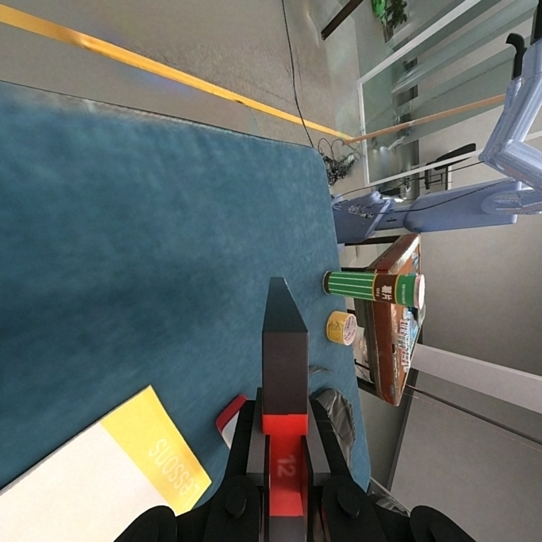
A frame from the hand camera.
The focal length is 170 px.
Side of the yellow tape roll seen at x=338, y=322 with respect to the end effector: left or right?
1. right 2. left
1. right
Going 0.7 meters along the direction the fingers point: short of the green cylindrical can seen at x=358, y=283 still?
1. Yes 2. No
2. No
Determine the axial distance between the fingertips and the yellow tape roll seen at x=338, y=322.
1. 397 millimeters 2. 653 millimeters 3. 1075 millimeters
1. 397 millimeters
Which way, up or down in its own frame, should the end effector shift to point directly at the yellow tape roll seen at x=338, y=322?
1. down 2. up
1. down
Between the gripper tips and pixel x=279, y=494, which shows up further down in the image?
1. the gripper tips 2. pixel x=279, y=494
2. pixel x=279, y=494
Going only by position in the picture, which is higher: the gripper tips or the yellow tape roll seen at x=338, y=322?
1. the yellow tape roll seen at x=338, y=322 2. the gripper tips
1. the yellow tape roll seen at x=338, y=322
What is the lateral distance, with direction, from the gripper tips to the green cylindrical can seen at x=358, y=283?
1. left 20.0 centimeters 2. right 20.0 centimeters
2. right 20.0 centimeters
